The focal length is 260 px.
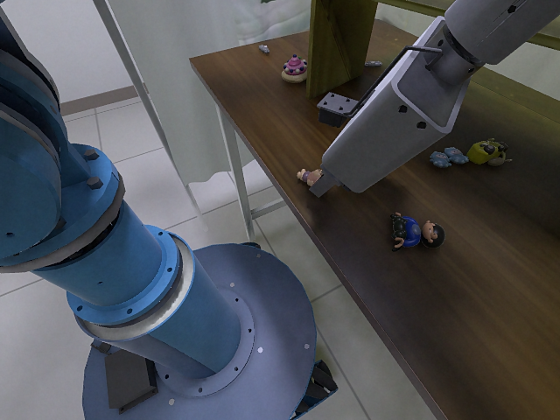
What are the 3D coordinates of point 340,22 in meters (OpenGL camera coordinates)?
(0.095, 0.292, -0.403)

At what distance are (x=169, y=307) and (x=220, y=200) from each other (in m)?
0.974

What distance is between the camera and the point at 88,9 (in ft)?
4.893

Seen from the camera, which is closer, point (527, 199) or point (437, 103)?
point (437, 103)

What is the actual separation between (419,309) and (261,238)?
0.936m

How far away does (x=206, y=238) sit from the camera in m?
1.161

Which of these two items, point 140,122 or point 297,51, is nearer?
point 297,51

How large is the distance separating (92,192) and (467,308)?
348 millimetres

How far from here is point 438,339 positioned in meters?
0.227

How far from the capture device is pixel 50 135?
183 mm

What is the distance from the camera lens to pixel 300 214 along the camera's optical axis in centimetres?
31.3

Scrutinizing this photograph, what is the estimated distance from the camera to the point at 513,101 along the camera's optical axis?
44.5 centimetres

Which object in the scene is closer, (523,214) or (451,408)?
(451,408)

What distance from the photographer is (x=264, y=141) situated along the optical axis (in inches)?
15.71

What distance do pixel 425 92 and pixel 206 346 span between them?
0.497 meters

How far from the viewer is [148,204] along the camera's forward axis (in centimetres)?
129.0

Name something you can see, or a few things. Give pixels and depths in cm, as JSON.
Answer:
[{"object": "pink toy", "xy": [291, 75], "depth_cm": 48.9}]

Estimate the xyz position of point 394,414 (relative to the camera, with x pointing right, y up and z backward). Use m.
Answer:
(0.341, -0.610, -0.773)
